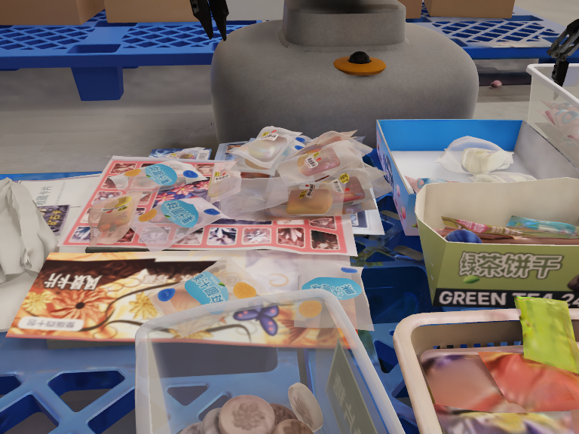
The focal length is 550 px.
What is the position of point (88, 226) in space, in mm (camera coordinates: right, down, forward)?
(-244, 11, 661)

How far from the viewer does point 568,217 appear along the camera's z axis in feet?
2.331

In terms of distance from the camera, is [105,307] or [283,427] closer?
[283,427]

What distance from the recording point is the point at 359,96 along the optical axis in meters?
0.967

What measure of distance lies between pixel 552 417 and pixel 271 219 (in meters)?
0.379

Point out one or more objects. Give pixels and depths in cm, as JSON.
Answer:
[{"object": "round candy", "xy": [311, 414], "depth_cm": 44.6}, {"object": "green sachet", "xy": [543, 344], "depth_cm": 44.6}, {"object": "clear snack packet", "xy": [167, 169], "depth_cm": 76.9}, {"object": "jelly lolly packet", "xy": [314, 202], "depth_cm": 66.5}]

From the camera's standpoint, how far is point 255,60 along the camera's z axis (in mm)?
1035

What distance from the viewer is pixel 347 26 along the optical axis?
104.6 cm

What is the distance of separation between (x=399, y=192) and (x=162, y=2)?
1402 millimetres

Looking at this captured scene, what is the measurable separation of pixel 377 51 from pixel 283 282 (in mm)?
623

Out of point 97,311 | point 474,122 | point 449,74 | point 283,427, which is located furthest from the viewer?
point 449,74

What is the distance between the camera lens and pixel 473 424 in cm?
38.7

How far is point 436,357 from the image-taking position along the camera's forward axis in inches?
18.24

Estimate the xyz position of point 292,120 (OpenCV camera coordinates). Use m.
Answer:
(0.006, -0.174, 0.986)

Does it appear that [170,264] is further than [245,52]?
No

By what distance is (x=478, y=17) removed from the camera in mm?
1944

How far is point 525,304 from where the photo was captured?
1.612 feet

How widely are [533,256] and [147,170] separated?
1.652 ft
